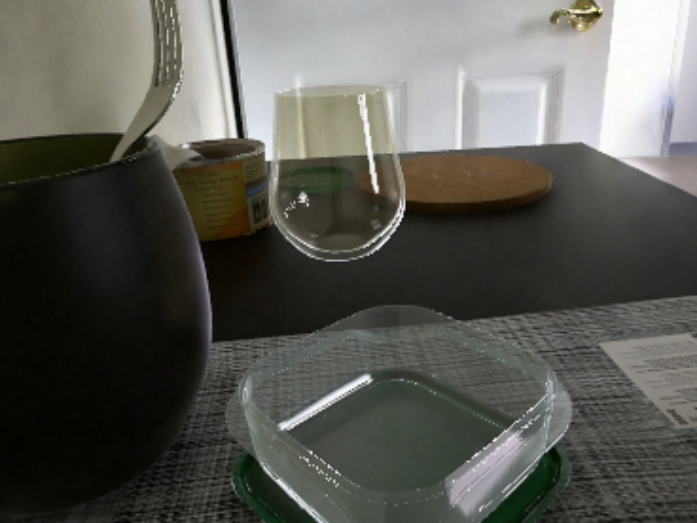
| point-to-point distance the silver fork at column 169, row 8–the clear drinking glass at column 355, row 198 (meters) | 0.163 |
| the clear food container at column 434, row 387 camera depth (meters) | 0.222 |
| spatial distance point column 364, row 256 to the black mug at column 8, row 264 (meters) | 0.257 |
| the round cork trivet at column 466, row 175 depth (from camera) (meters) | 0.530 |
